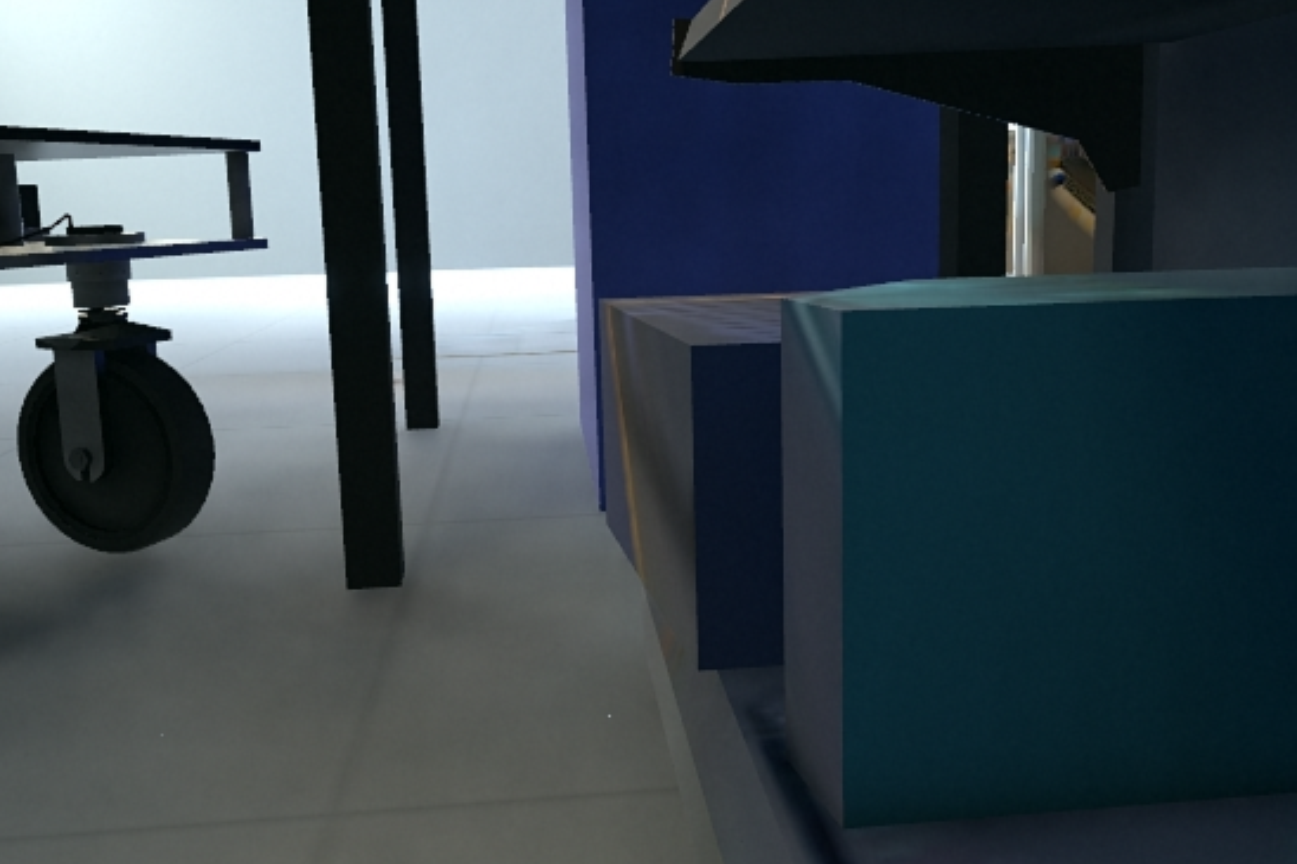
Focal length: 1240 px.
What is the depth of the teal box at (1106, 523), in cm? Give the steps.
Physical span ≈ 14.0 cm
Edge pixels: (1098, 272), (1116, 806)
Apparent span = √((1116 - 1098)² + (806 - 272)²) = 534 px
Distance from the camera = focal length · physical span / apparent span = 1240 · 14.0 / 534 = 32.5 cm
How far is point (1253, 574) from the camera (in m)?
0.31
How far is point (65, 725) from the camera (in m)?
0.77
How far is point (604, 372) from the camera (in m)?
0.58
